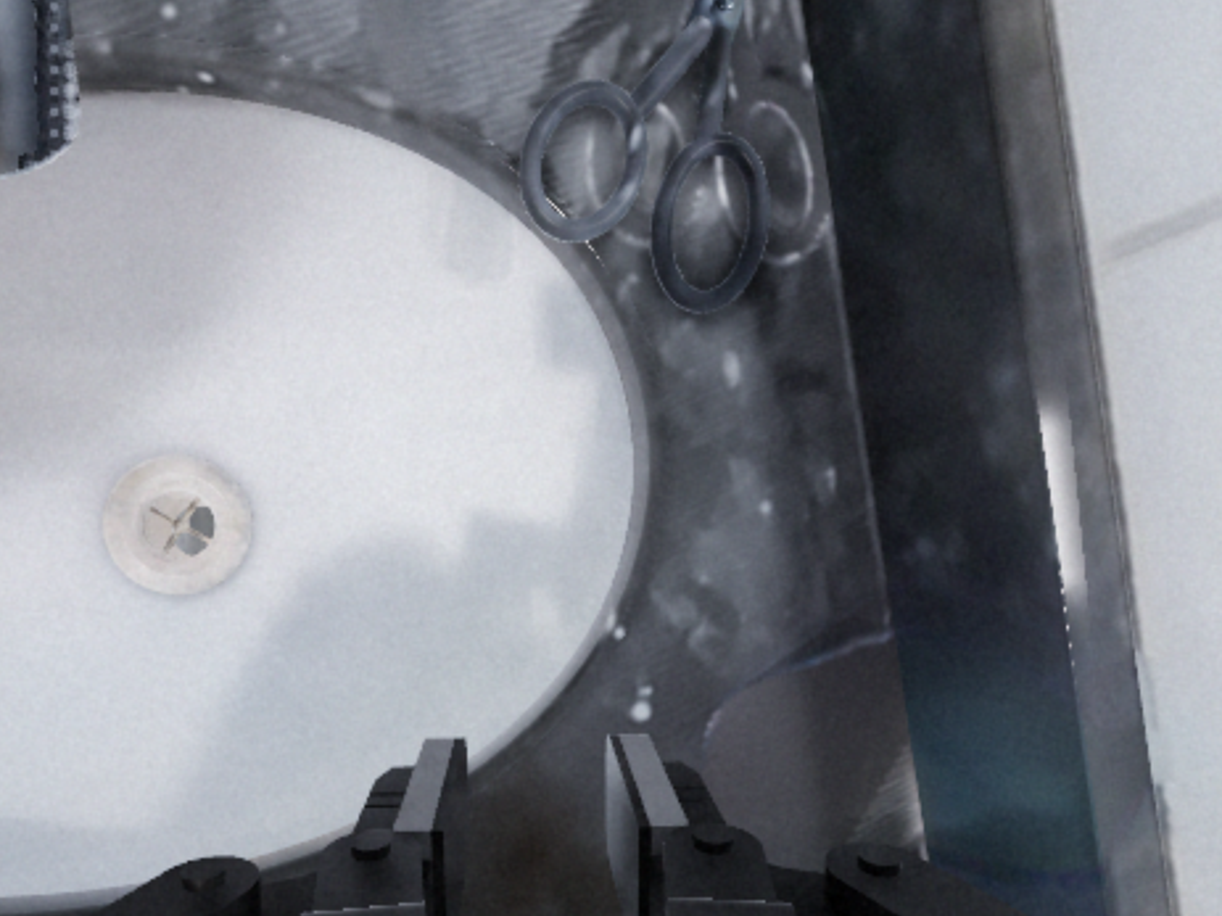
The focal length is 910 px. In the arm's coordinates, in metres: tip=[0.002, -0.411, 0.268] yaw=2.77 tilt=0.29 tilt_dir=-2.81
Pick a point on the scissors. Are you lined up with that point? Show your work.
Scissors: at (700, 30)
Spot straight below the gripper: (409, 677)
Gap right in the picture ≈ 0.086 m
Gap up in the picture ≈ 0.211 m
Picture right, in the arm's axes = (cos(yaw), sin(yaw)) = (cos(2.77), sin(2.77)) = (-0.932, 0.363)
Picture up, in the arm's axes = (-sin(yaw), cos(yaw)) = (-0.363, -0.932)
Move = gap right · picture right + gap up · picture up = 0.086 · (-0.932, 0.363) + 0.211 · (-0.363, -0.932) = (-0.157, -0.165) m
Target = tip + move = (0.002, -0.411) + (-0.157, -0.165) = (-0.155, -0.576) m
Distance to move = √((-0.157)² + (-0.165)²) = 0.228 m
Lined up (within 0.02 m)? 0.228 ≥ 0.02, so no
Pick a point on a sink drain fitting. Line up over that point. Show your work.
Sink drain fitting: at (128, 505)
Spot straight below the gripper: (409, 677)
Gap right in the picture ≈ -0.106 m
Gap up in the picture ≈ 0.069 m
Picture right, in the arm's axes = (cos(yaw), sin(yaw)) = (cos(2.77), sin(2.77)) = (-0.932, 0.363)
Picture up, in the arm's axes = (-sin(yaw), cos(yaw)) = (-0.363, -0.932)
Move = gap right · picture right + gap up · picture up = -0.106 · (-0.932, 0.363) + 0.069 · (-0.363, -0.932) = (0.074, -0.103) m
Target = tip + move = (0.002, -0.411) + (0.074, -0.103) = (0.076, -0.514) m
Distance to move = √(0.074² + (-0.103)²) = 0.127 m
Already lined up (within 0.02 m)? 0.127 ≥ 0.02, so no
